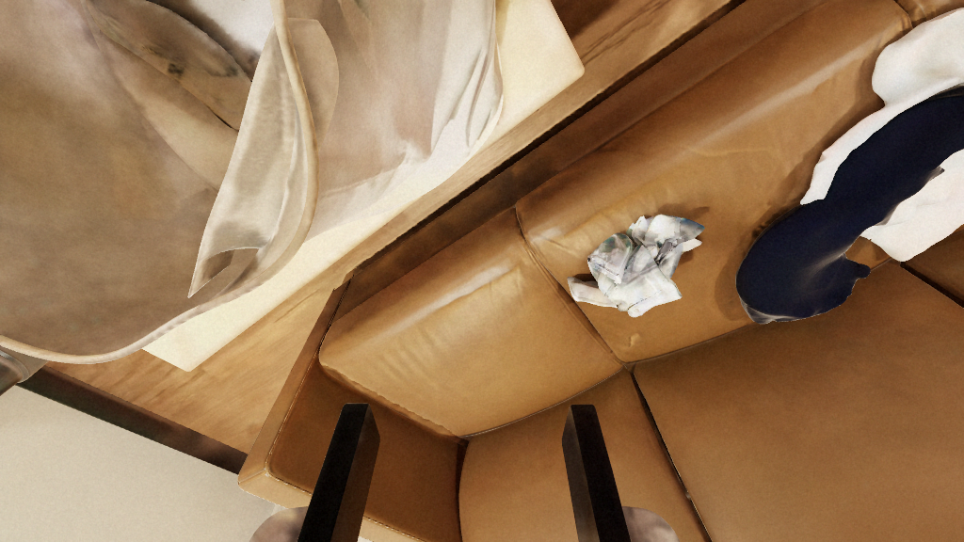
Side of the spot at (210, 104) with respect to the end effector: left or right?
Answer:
Left.
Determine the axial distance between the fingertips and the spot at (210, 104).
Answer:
33.9 centimeters.
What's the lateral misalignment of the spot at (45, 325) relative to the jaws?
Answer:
Left: 26.1 centimeters.
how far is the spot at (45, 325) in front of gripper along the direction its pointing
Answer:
9.0 centimeters.
